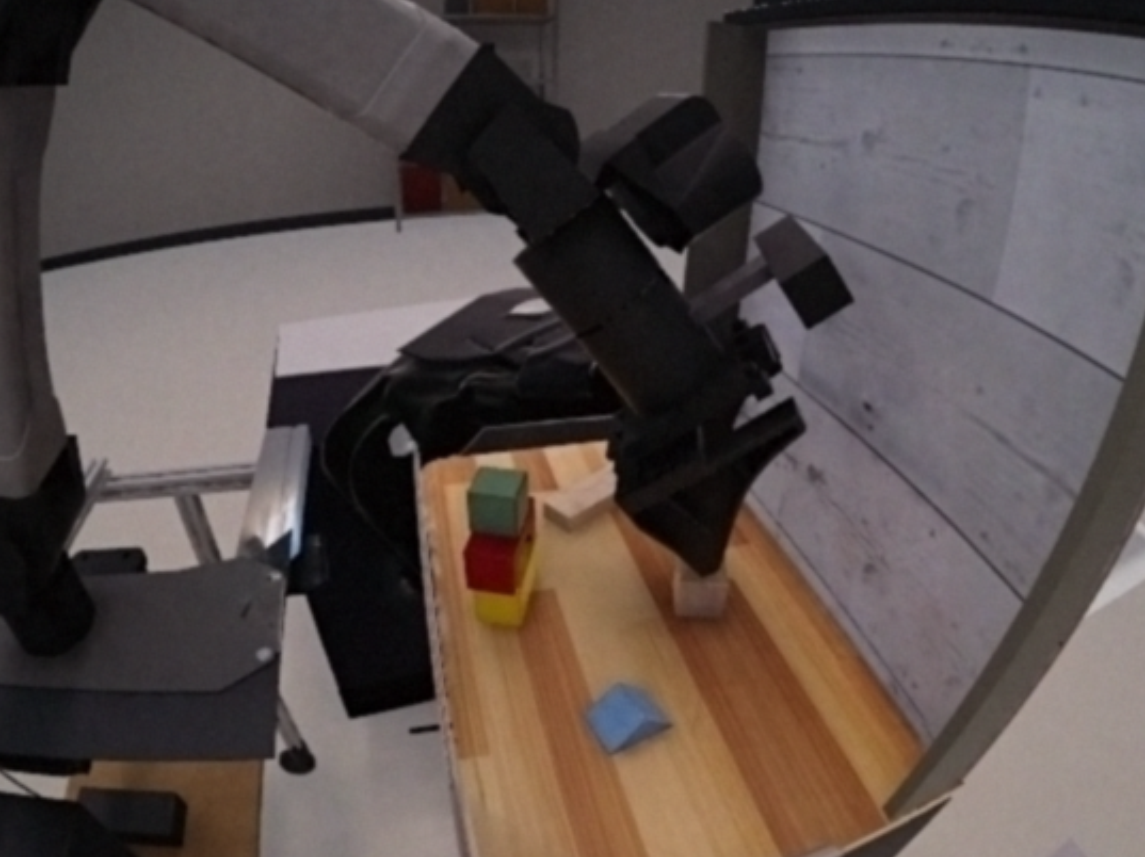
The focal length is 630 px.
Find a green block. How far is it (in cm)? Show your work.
Location: (487, 506)
Endpoints: (497, 467), (497, 535)
Span in the image = 535 − 467 = 68 px
Real span ≈ 3.9 cm
Depth = focal length × real span / span in the image = 630 × 3.9 / 68 = 36.1 cm
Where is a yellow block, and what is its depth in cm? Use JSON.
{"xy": [487, 608], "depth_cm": 36.9}
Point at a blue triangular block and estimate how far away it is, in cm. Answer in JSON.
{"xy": [617, 713], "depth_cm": 30.4}
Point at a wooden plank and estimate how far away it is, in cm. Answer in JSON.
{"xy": [600, 499], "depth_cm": 46.7}
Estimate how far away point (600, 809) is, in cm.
26.6
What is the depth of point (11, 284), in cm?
20.4
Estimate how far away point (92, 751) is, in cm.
23.5
